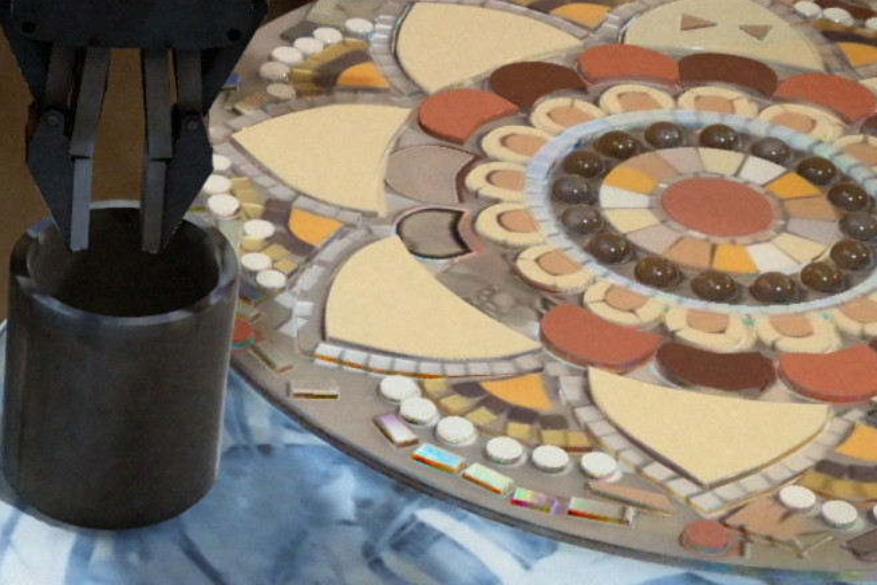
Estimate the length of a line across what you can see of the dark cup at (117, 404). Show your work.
Real span ≈ 12.1 cm
Opposite edges: (111, 529), (127, 199)
Apparent span = sqrt((127 - 111)^2 + (529 - 199)^2) = 330 px
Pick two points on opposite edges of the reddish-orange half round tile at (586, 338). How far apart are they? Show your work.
Real span ≈ 4.6 cm
Opposite edges: (539, 322), (645, 360)
Apparent span = sqrt((645 - 539)^2 + (360 - 322)^2) = 113 px
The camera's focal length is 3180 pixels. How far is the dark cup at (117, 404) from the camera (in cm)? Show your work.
Distance from the camera = focal length * real span / apparent span = 3180 * 12.1 / 330 = 116.6 cm
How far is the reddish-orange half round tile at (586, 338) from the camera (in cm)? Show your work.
Distance from the camera = focal length * real span / apparent span = 3180 * 4.6 / 113 = 129.5 cm
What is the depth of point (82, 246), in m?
1.11
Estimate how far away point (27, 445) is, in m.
1.15
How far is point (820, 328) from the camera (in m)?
1.29
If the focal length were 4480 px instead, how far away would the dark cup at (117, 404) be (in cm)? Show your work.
Distance from the camera = focal length * real span / apparent span = 4480 * 12.1 / 330 = 164.3 cm
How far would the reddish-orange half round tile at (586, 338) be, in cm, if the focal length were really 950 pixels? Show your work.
Distance from the camera = focal length * real span / apparent span = 950 * 4.6 / 113 = 38.7 cm
